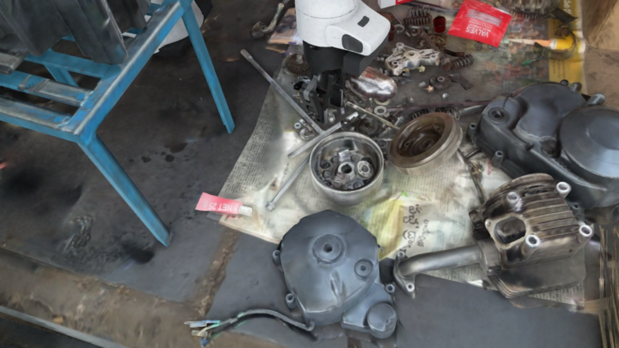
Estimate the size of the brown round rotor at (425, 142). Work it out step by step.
True size ≈ 11.2 cm
Opposite edges: (393, 164), (457, 122)
Size in pixels = sqrt((457 - 393)^2 + (164 - 122)^2) = 77 px
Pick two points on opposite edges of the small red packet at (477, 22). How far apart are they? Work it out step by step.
True size ≈ 9.8 cm
Opposite edges: (457, 15), (504, 33)
Size in pixels = sqrt((504 - 457)^2 + (33 - 15)^2) = 50 px
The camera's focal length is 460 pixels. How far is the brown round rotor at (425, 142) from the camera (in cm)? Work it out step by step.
Depth = focal length * true size / size in pixels = 460 * 11.2 / 77 = 66.9 cm
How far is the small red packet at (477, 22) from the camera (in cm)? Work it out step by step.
Depth = focal length * true size / size in pixels = 460 * 9.8 / 50 = 90.2 cm
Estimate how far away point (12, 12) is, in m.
0.445
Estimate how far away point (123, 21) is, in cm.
52.0
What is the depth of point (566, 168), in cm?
63.8
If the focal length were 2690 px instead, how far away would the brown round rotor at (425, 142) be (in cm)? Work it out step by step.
Depth = focal length * true size / size in pixels = 2690 * 11.2 / 77 = 391.3 cm
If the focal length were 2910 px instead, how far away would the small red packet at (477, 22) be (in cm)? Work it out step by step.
Depth = focal length * true size / size in pixels = 2910 * 9.8 / 50 = 570.4 cm
